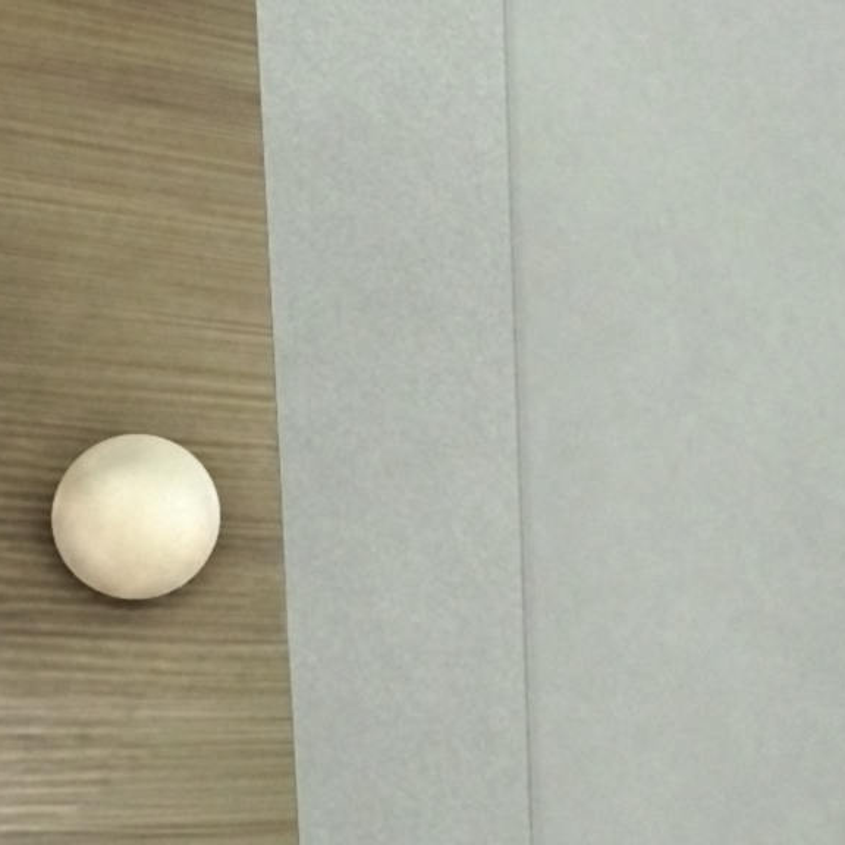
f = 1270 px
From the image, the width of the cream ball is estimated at four centimetres.
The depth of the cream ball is thirty centimetres.
